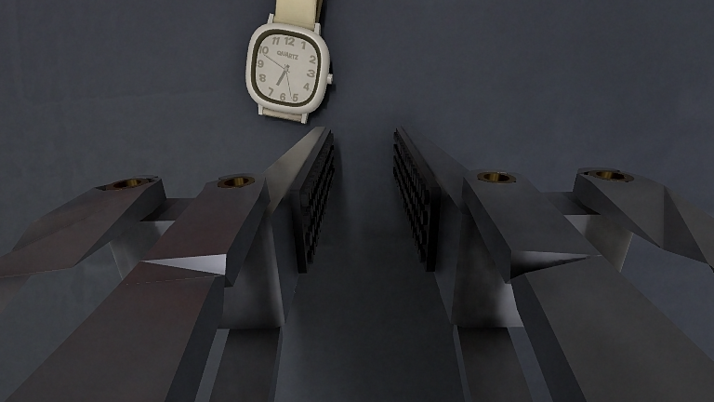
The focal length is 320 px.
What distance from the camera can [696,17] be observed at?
14.5 centimetres

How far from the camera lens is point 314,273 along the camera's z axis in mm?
154

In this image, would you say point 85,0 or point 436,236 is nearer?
point 436,236

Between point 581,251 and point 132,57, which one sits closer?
point 581,251

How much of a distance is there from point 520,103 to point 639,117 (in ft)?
0.177

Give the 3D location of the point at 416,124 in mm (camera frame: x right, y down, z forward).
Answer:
(28, -35, 150)

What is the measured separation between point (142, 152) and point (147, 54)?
0.046 m

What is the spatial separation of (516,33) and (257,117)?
0.125m

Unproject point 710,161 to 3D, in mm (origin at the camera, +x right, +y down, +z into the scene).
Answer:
(161, -18, 147)

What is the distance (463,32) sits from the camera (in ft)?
0.486

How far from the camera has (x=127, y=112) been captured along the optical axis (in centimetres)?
15.3

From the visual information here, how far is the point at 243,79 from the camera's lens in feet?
0.497

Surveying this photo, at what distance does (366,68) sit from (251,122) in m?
0.059

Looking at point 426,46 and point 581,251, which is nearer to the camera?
point 581,251

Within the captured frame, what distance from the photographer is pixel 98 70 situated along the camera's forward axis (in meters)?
0.153

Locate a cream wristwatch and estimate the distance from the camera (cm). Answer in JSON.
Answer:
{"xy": [288, 52], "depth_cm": 13.3}

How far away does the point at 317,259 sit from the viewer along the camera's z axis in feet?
0.503

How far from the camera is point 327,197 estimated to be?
10.7 centimetres
